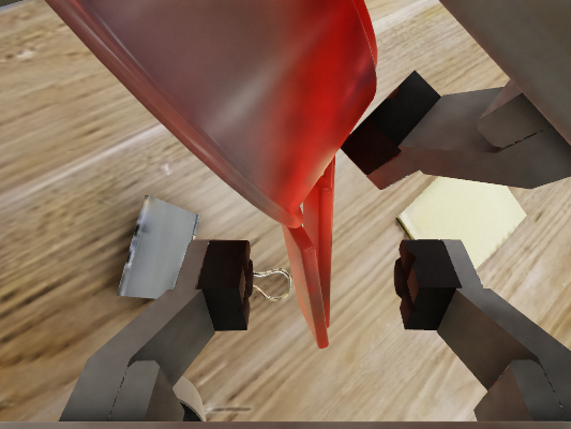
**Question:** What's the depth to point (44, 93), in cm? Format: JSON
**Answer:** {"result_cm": 22.4}

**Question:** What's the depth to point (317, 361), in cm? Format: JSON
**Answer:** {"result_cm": 23.1}

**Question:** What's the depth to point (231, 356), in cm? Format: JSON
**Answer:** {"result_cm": 21.9}

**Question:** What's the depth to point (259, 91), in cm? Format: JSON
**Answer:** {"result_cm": 4.7}

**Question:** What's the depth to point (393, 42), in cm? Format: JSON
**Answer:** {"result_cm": 31.0}

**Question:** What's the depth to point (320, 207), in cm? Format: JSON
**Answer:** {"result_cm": 7.6}

